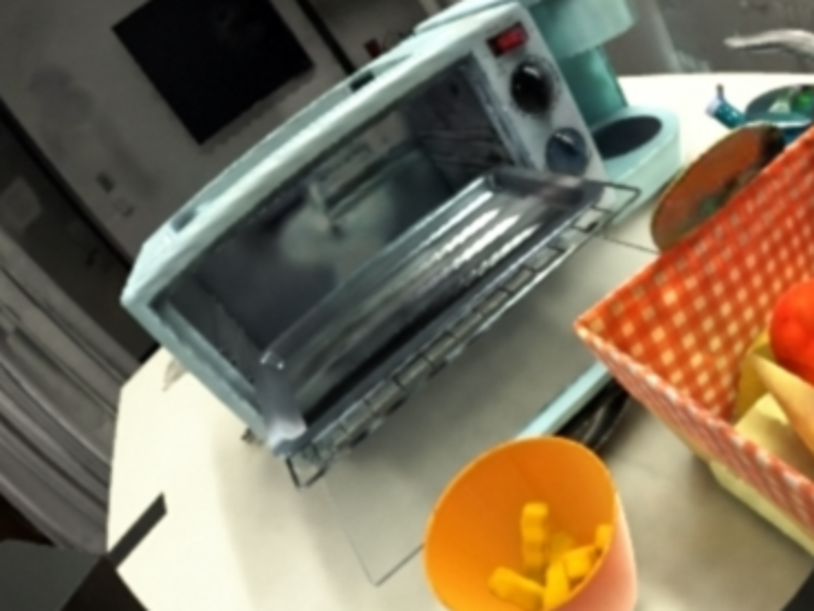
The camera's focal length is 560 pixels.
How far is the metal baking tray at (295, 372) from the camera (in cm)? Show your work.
True span ≈ 22.1 cm
Opposite edges: (262, 417), (554, 173)
Apparent span = sqrt((554 - 262)^2 + (417 - 173)^2) = 381 px
Depth = focal length * true span / apparent span = 560 * 22.1 / 381 = 32.5 cm
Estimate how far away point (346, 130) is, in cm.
30.1
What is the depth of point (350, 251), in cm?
50.2
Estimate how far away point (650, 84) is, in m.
0.641
